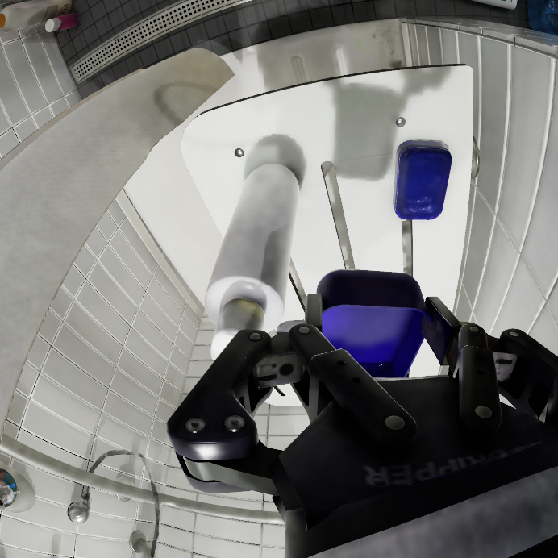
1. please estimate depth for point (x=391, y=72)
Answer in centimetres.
24.4 centimetres from the camera.
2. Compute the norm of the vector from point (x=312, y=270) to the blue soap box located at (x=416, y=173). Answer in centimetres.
My estimate is 21.7 centimetres.
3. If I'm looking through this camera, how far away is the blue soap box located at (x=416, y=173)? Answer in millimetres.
Roughly 307 millimetres from the viewpoint.
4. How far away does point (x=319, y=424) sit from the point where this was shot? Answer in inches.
It's roughly 3.0 inches from the lens.
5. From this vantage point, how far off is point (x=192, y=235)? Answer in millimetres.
Maybe 1102 millimetres.
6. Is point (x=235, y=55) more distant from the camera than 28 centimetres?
yes
